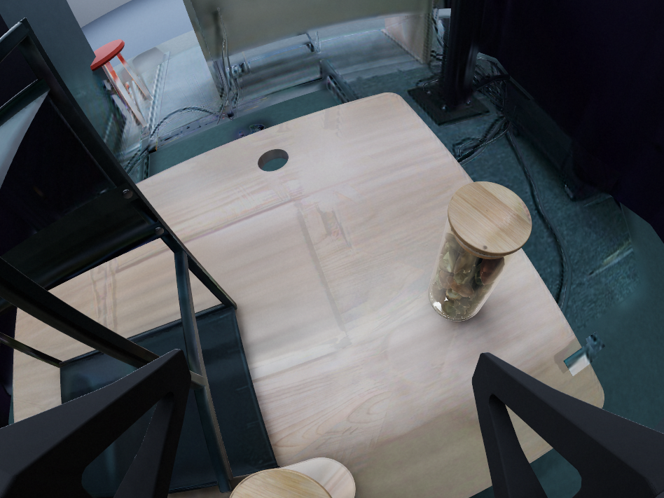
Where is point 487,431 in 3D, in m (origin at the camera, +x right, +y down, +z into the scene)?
(0.049, 0.059, 0.093)

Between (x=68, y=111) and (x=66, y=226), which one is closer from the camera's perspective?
(x=68, y=111)

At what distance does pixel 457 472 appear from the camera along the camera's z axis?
276mm

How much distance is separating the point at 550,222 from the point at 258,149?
101.1 centimetres

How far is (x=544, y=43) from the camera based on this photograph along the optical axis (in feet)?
3.339

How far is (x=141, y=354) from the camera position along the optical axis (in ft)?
0.511

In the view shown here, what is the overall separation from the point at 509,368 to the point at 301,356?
0.972ft

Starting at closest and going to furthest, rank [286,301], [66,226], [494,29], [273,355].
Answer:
[66,226]
[273,355]
[286,301]
[494,29]

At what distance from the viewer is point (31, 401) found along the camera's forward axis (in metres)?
0.355

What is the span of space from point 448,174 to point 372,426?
34.6 centimetres

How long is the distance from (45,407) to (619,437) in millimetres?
603

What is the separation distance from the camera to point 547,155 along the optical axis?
3.851ft

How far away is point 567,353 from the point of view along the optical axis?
31.6cm

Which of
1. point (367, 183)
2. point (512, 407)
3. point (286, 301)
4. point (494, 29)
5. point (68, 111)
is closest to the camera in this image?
point (512, 407)

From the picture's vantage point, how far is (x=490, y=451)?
0.088 m

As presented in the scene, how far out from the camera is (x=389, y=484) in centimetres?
28.0

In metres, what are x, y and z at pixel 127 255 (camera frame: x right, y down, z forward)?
(-0.311, 0.008, 0.466)

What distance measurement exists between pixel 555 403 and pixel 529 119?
4.812 feet

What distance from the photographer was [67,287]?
0.453 meters

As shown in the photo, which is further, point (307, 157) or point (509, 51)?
point (509, 51)

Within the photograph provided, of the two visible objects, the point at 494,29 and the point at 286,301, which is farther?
the point at 494,29

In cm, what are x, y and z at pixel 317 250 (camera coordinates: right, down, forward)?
(-1.8, 0.2, 42.7)

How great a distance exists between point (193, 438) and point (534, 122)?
1474 mm
